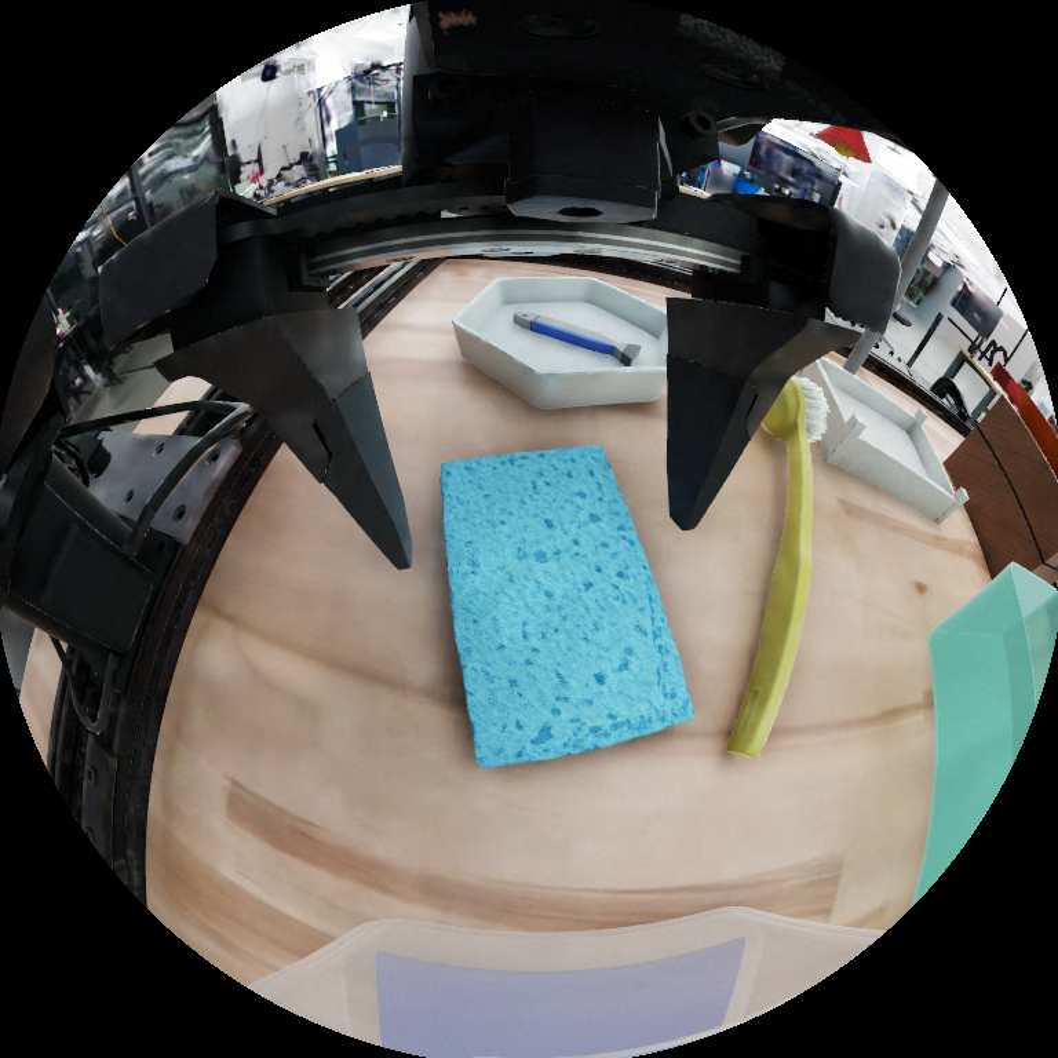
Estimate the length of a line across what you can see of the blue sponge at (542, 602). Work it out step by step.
True span ≈ 6.2 cm
Opposite edges: (453, 618), (654, 583)
Span in the image = √((654 - 453)² + (618 - 583)²) = 204 px
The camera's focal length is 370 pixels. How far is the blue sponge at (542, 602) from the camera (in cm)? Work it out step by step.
Depth = focal length × true span / span in the image = 370 × 6.2 / 204 = 11.2 cm
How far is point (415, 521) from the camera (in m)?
0.14
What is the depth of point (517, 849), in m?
0.08
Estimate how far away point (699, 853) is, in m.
0.08
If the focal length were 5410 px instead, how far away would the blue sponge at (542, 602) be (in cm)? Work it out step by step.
Depth = focal length × true span / span in the image = 5410 × 6.2 / 204 = 164.4 cm
